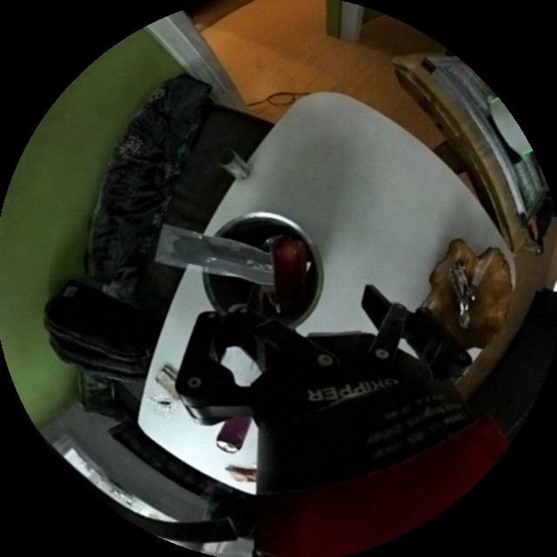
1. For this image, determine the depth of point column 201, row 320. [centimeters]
In camera coordinates, point column 201, row 320 has a depth of 9.8 cm.
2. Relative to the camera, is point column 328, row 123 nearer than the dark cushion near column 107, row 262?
Yes.
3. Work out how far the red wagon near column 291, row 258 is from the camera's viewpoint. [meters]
Relative to the camera, the red wagon near column 291, row 258 sits at a depth of 0.293 m.
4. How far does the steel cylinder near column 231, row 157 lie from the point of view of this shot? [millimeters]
Measured from the camera, the steel cylinder near column 231, row 157 is 262 mm away.
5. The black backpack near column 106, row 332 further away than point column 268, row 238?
Yes.
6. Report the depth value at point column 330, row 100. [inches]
Looking through the camera, point column 330, row 100 is about 11.1 in away.
